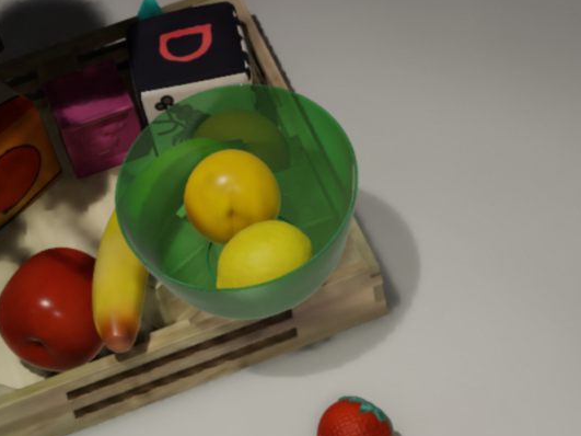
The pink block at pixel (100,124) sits 1.40 m from the camera.
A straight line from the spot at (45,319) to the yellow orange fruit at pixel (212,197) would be 0.13 m long.
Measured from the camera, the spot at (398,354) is 1.29 m away.
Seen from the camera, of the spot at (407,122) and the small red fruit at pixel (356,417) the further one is the spot at (407,122).
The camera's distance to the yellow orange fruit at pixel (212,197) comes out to 1.24 m.
